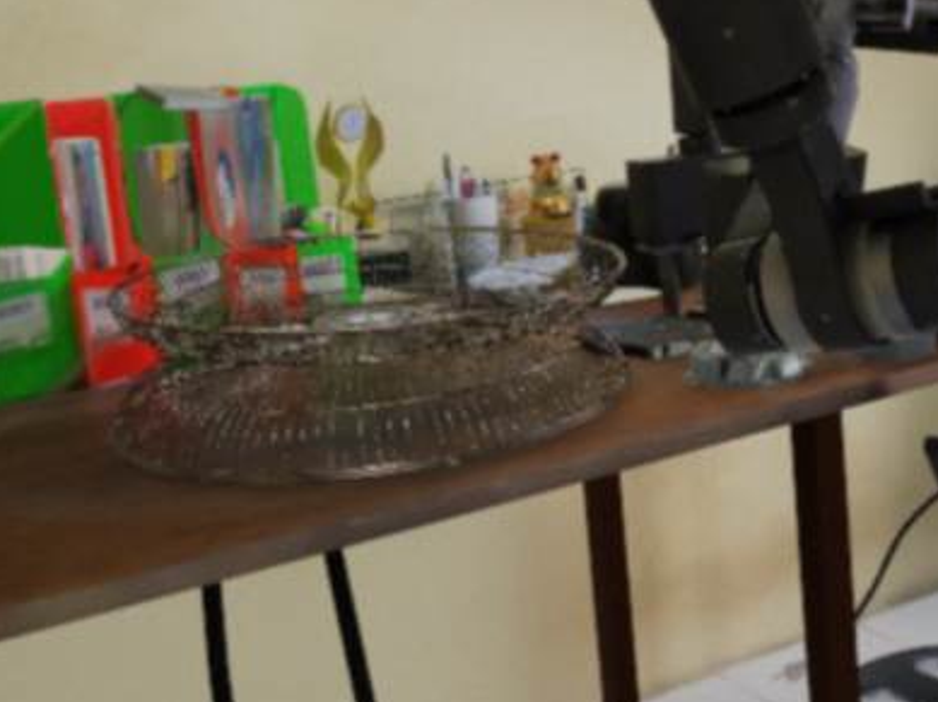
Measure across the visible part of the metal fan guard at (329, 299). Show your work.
Real size ≈ 48.2 cm
Opposite edges: (113, 318), (621, 275)
Apparent size = √((621 - 113)² + (318 - 275)²) = 510 px
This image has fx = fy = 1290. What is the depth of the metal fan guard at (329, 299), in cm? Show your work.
Depth = focal length × real size / apparent size = 1290 × 48.2 / 510 = 121.9 cm
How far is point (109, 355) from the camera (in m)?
1.378
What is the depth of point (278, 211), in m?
1.497
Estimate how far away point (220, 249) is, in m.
1.436
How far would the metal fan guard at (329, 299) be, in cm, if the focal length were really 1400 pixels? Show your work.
Depth = focal length × real size / apparent size = 1400 × 48.2 / 510 = 132.3 cm
